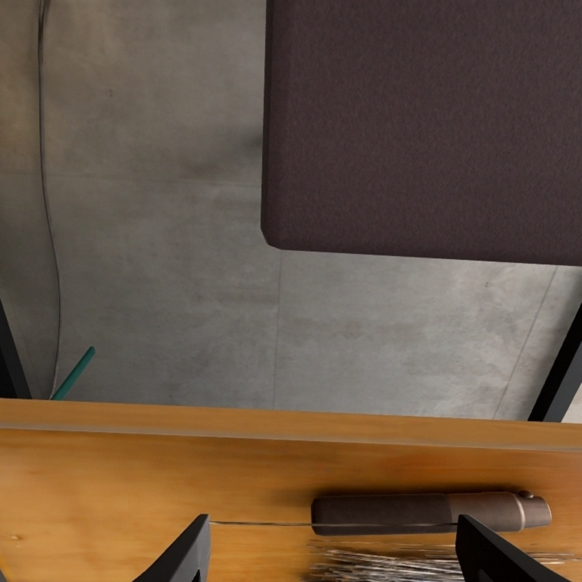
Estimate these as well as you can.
- Tell which is farther away: pixel <336, 176> or pixel <73, 504>. Answer in a sentence.
- Pixel <336, 176> sits farther back.
- What is the distance between the camera and pixel <399, 348>? Answer in a sentence.
- Pixel <399, 348> sits about 38.0 in away.
- Depth to pixel <260, 384>, please. Answer in a sentence.
- The depth is 40.0 in.
